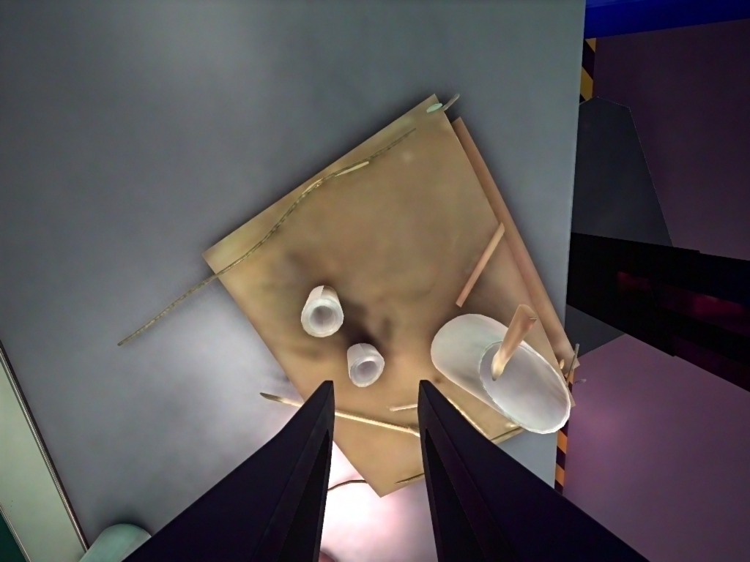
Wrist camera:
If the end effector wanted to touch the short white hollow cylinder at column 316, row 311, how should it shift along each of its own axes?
Left: 2.4 cm / up: 1.6 cm / forward: 3.0 cm.
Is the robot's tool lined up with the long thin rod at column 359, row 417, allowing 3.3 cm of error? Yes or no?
No.
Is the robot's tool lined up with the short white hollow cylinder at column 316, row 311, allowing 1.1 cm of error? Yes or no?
No.
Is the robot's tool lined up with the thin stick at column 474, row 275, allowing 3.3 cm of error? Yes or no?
No.
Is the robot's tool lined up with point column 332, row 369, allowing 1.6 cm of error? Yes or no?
No.
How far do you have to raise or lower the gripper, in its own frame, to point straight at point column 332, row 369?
Down: 2.9 cm.
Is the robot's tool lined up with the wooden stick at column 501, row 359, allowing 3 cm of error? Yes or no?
No.
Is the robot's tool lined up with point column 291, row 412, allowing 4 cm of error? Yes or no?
No.
